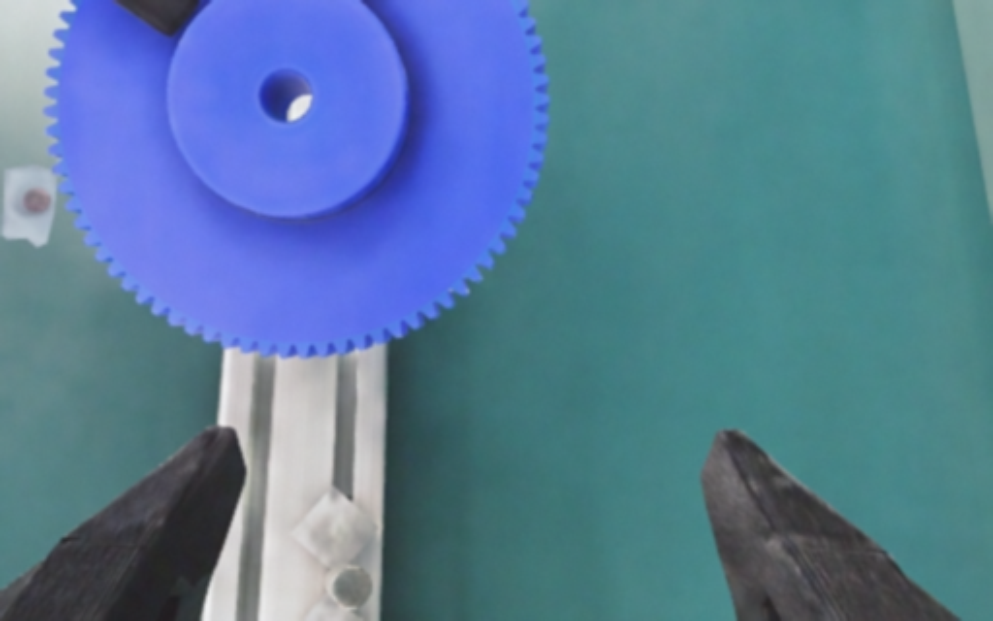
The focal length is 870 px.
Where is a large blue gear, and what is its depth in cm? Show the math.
Position in the image: (202, 195)
Opposite edges: (65, 179), (538, 179)
Apparent size = 538 - 65 = 473 px
True size: about 11.5 cm
Distance = focal length * true size / apparent size = 870 * 11.5 / 473 = 21.2 cm
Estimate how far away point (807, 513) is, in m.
0.112
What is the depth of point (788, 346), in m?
0.409
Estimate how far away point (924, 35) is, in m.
0.479
